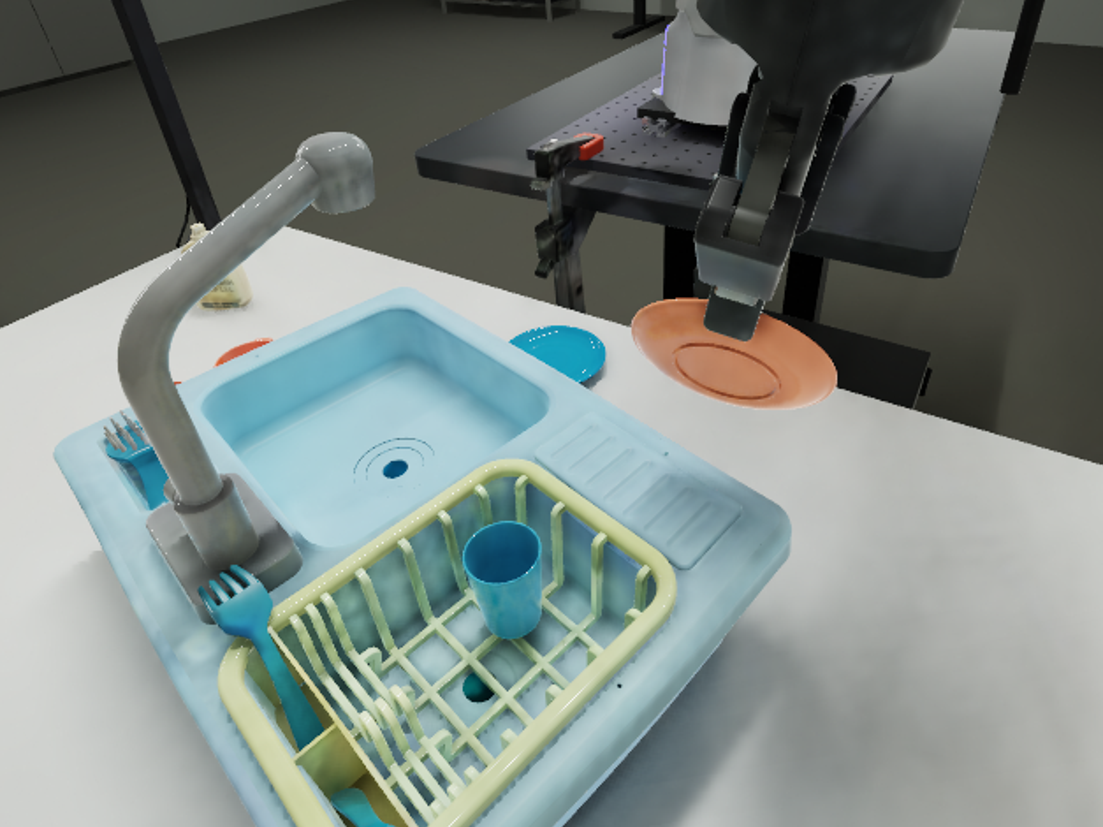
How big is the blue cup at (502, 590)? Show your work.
Actual size ≈ 6.2 cm
Opposite edges: (502, 520), (502, 638)
Size in pixels = 638 − 520 = 118 px
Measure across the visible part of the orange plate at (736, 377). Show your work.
Actual size ≈ 9.8 cm
Opposite edges: (631, 329), (837, 382)
Size in pixels = √((837 − 631)² + (382 − 329)²) = 213 px
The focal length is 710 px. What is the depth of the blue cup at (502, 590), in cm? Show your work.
Distance from the camera = focal length × actual size / size in pixels = 710 × 6.2 / 118 = 37.3 cm
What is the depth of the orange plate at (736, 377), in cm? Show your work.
Distance from the camera = focal length × actual size / size in pixels = 710 × 9.8 / 213 = 32.7 cm
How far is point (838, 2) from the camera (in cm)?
17.7
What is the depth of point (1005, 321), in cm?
184.7
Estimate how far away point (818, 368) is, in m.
0.310
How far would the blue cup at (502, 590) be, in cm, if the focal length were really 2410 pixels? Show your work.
Distance from the camera = focal length × actual size / size in pixels = 2410 × 6.2 / 118 = 126.6 cm
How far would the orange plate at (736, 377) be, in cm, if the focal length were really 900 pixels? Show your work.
Distance from the camera = focal length × actual size / size in pixels = 900 × 9.8 / 213 = 41.4 cm
